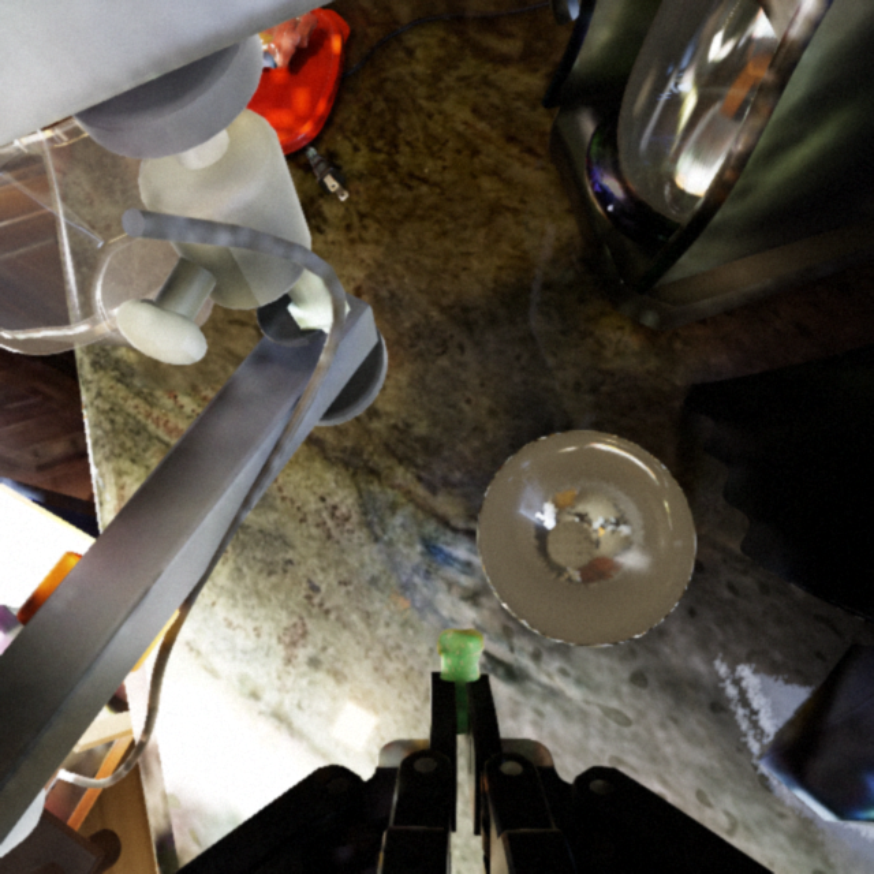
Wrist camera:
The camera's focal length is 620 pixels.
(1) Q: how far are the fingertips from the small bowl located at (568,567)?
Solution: approximately 9.2in
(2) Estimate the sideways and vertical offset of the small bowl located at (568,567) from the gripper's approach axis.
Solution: 3.1in right / 1.5in down
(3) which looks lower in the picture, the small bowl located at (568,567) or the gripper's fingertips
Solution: the gripper's fingertips
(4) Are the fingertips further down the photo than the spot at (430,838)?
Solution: no
